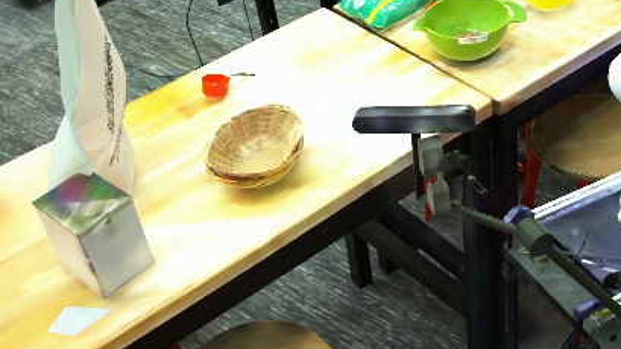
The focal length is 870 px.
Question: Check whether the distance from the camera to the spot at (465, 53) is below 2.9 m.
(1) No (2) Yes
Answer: (2) Yes

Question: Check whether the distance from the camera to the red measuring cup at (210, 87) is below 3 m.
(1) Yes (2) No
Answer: (1) Yes

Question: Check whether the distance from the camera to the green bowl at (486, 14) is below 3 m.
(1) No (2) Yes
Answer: (2) Yes

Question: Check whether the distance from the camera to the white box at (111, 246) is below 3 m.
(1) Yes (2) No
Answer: (1) Yes

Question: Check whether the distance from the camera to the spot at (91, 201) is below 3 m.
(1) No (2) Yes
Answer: (2) Yes

